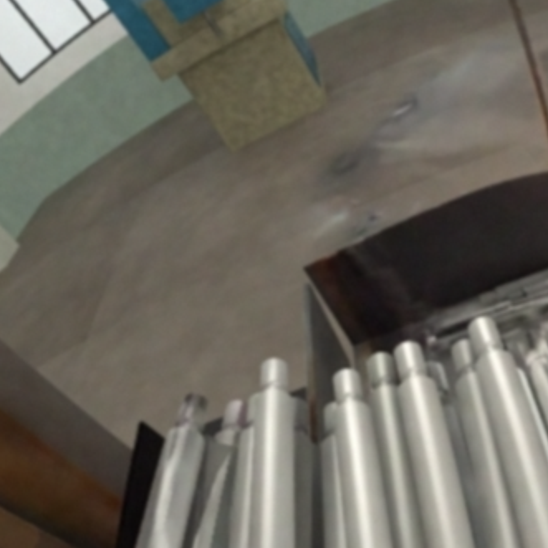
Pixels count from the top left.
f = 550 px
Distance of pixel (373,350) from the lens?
Approx. 52.4 cm
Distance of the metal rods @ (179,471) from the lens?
Approx. 15.6 cm
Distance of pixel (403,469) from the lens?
Approx. 15.0 cm
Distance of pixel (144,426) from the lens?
Approx. 18.8 cm
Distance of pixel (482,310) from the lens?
Approx. 49.1 cm
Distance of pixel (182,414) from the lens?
Approx. 17.7 cm
